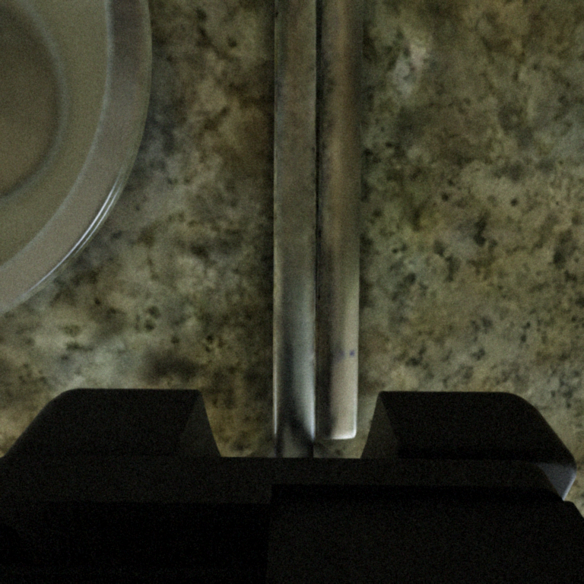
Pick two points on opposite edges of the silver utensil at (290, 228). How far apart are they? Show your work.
Real size: about 1.5 cm
Endpoints: (273, 228), (315, 228)
Apparent size = 315 - 273 = 42 px
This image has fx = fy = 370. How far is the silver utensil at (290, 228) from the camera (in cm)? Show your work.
Distance from the camera = focal length * real size / apparent size = 370 * 1.5 / 42 = 13.2 cm
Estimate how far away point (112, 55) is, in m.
0.078
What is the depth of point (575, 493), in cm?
18.6
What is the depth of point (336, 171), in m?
0.129
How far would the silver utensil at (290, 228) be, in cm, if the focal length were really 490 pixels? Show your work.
Distance from the camera = focal length * real size / apparent size = 490 * 1.5 / 42 = 17.5 cm
